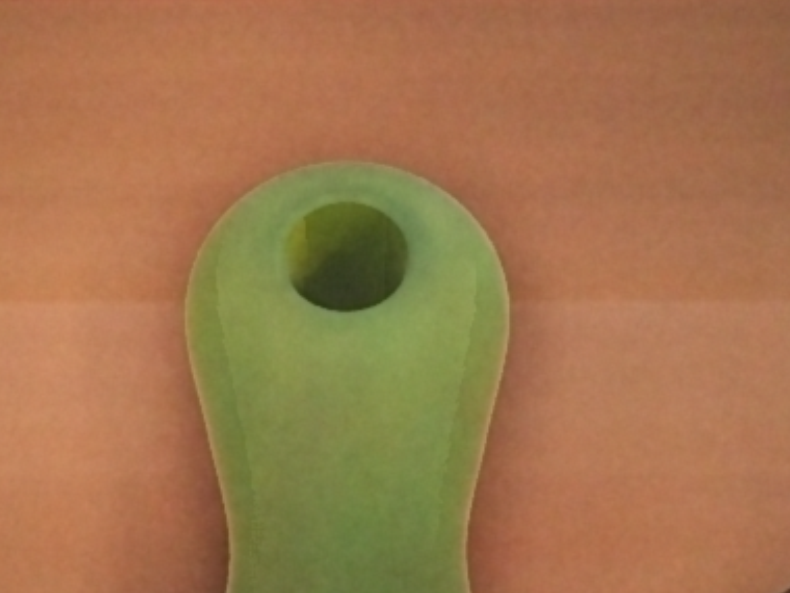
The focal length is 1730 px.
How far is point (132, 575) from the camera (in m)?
0.13
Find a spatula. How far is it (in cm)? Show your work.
Position in the image: (348, 577)
Edge pixels: (218, 482), (476, 482)
Size in pixels = 476 − 218 = 258 px
True size ≈ 1.8 cm
Depth = focal length × true size ÷ size in pixels = 1730 × 1.8 ÷ 258 = 12.1 cm
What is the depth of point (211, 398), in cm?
12.0
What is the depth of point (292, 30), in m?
0.15
